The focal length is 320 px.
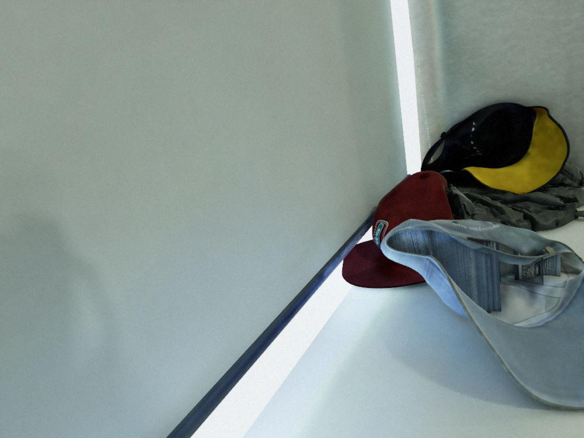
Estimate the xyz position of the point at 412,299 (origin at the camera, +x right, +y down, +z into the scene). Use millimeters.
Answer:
(153, 103, 413)

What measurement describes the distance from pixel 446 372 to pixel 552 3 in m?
0.64

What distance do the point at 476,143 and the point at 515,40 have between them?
0.19 metres

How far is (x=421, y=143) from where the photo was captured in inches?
30.57

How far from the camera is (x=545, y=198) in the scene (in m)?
0.52

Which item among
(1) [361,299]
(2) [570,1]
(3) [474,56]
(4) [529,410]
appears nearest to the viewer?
(4) [529,410]

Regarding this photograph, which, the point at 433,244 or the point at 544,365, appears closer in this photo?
the point at 544,365

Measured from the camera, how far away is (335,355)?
14.02 inches

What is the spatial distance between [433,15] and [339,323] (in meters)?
0.64

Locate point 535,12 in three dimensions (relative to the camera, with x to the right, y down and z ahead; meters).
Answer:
(0.424, -0.359, 0.564)

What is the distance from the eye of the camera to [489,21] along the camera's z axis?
60.9 cm

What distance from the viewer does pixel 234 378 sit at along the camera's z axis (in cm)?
30.0

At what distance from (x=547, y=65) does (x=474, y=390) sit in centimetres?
60.1

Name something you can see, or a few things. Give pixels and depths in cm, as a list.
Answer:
- grey cap [507, 296]: 36.7 cm

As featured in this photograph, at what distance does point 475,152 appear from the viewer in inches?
27.34

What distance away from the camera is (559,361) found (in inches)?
10.83

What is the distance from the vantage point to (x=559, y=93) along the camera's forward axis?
58.6 cm

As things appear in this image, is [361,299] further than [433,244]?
Yes
